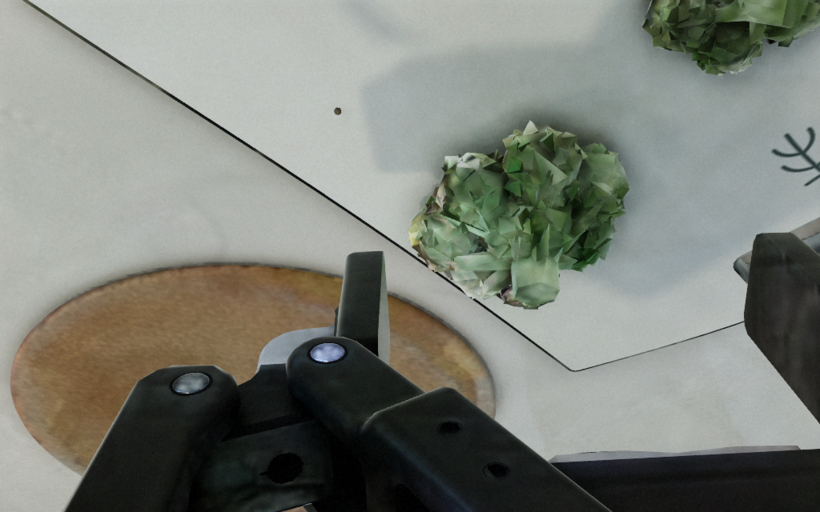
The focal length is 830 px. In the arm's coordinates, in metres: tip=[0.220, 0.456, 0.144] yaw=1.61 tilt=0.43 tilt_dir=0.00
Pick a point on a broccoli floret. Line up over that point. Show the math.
Broccoli floret: pixel (561, 212)
Where the gripper would land: (529, 92)
Error right in the image ≈ 0.007 m
Error up in the image ≈ -0.020 m
Image right, in the arm's axes = (cos(yaw), sin(yaw)) = (cos(1.61), sin(1.61)) = (-0.039, 0.999)
Image up, in the arm's axes = (-sin(yaw), cos(yaw)) = (-0.999, -0.039)
Move = error right × image right + error up × image up = 0.007 × (-0.039, 0.999) + (-0.020) × (-0.999, -0.039) = (0.020, 0.008) m
Target = tip + move = (0.220, 0.456) + (0.020, 0.008) = (0.240, 0.464) m
Distance to move = √(0.020² + 0.008²) = 0.022 m
Lined up to begin with (within 0.02 m)? 0.022 ≥ 0.02, so no
